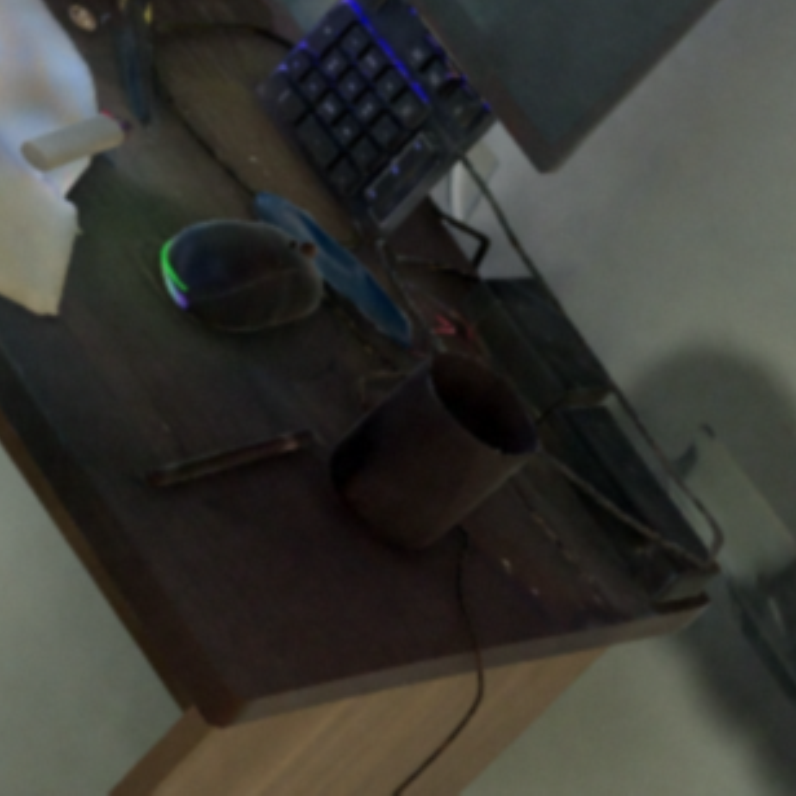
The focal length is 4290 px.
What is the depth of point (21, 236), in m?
2.350
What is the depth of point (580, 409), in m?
2.567
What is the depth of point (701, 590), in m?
2.550
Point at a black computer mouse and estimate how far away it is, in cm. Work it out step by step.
Position in the image: (270, 264)
Opposite edges: (242, 222), (242, 330)
Span in the image = 330 - 222 = 108 px
Real span ≈ 6.2 cm
Depth = focal length * real span / span in the image = 4290 * 6.2 / 108 = 246.3 cm
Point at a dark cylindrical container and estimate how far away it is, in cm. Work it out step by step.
Position in the image: (443, 458)
Opposite edges: (357, 519), (506, 382)
Span in the image = sqrt((506 - 357)^2 + (519 - 382)^2) = 202 px
Real span ≈ 11.3 cm
Depth = focal length * real span / span in the image = 4290 * 11.3 / 202 = 240.0 cm
